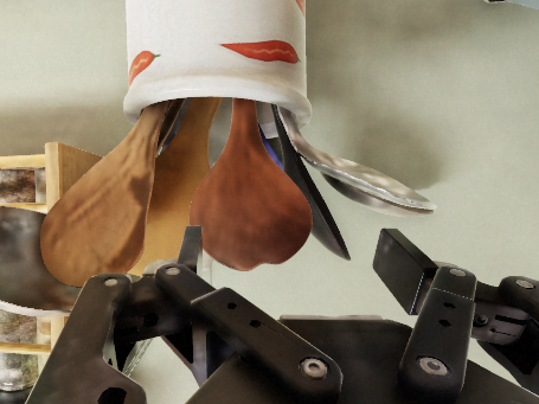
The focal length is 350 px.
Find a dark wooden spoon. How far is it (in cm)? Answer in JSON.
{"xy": [231, 204], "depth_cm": 18.4}
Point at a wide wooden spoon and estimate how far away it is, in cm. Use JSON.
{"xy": [107, 194], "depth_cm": 22.0}
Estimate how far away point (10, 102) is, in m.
0.395
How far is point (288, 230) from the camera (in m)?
0.184
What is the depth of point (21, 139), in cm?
39.5
